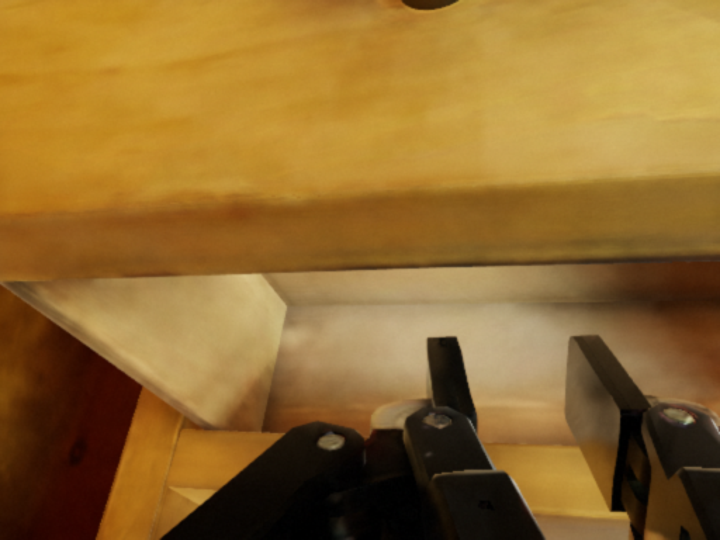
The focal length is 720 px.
depth of pixel (83, 272)
Answer in centimeters. Roughly is fine. Leave out the unit.

13

Work out how far pixel (536, 422) is from the camera's viewpoint. Answer in centimeters. Roughly is fine. Leave out the unit.

22

how far between pixel (536, 422) and pixel (335, 51)
Answer in centimeters. Roughly is fine. Leave out the unit.

15

Judging by depth only, is pixel (675, 206) nearer to the viewer than pixel (335, 51)? Return a boolean.

true

